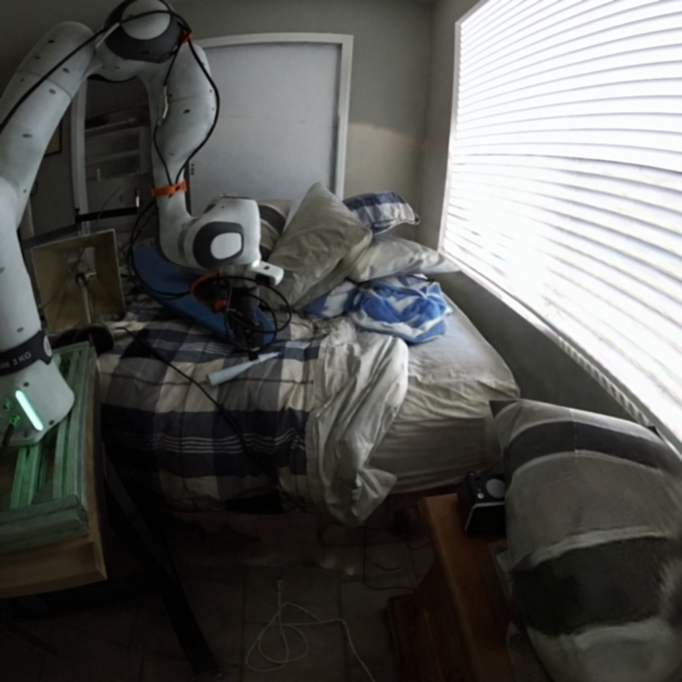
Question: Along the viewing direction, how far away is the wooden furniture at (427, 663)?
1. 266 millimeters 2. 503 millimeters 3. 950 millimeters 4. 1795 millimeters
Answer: 2.

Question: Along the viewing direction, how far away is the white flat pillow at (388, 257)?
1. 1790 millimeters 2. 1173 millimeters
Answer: 2.

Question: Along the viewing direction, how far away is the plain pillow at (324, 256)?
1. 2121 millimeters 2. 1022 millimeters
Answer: 2.

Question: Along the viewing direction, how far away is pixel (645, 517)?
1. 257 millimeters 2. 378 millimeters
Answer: 1.

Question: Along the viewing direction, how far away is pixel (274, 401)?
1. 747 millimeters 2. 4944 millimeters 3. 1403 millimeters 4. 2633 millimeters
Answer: 1.

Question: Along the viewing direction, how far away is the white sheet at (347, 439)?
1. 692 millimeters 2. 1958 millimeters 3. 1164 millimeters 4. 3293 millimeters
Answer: 1.

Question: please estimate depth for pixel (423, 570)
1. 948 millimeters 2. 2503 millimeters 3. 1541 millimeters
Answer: 1.

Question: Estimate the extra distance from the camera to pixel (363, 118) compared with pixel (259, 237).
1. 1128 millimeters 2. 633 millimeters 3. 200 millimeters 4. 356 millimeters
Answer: 1.

